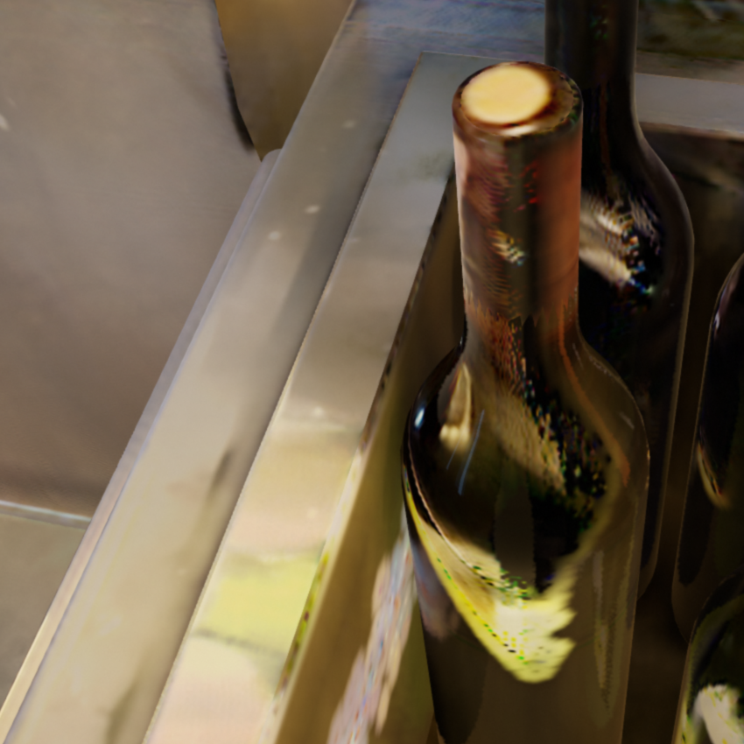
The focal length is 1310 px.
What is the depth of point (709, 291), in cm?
46.2
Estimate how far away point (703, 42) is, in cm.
45.6
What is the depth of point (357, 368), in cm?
35.6
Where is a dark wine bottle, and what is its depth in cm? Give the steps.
Pixel: (558, 597)
Endpoints: (408, 412), (639, 412)
Size in the image = 639 - 408 = 231 px
Real size ~ 6.1 cm
Depth = focal length * real size / size in the image = 1310 * 6.1 / 231 = 34.6 cm
